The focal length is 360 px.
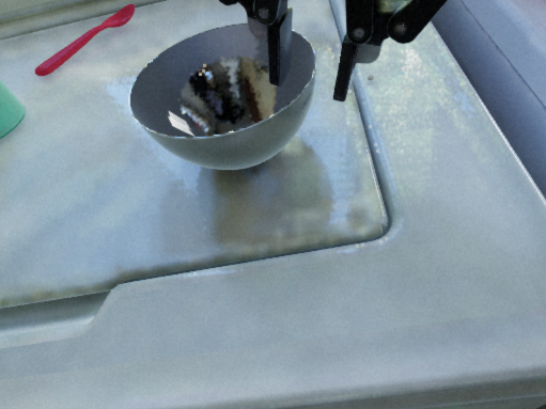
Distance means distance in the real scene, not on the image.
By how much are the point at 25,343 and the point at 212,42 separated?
0.23m

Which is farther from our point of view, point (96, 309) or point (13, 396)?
point (96, 309)

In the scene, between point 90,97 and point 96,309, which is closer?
point 96,309

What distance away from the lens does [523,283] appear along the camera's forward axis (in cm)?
17.1

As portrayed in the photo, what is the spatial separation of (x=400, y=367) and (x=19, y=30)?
67.2 centimetres

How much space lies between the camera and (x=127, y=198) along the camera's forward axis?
274mm

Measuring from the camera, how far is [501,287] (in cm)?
17.3

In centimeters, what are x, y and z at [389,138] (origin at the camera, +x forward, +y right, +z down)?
(25.5, 8.4, -4.8)

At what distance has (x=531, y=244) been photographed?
182 millimetres

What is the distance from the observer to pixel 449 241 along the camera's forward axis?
0.639 ft

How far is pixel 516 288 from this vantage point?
17.1 centimetres

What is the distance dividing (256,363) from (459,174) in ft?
0.54

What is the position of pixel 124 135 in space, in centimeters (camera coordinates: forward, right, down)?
(32.1, -12.7, -5.9)

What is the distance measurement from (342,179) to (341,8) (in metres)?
0.25

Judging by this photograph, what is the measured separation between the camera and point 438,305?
0.17m

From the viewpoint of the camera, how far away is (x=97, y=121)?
34.3cm

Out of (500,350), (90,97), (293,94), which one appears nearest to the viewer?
(500,350)
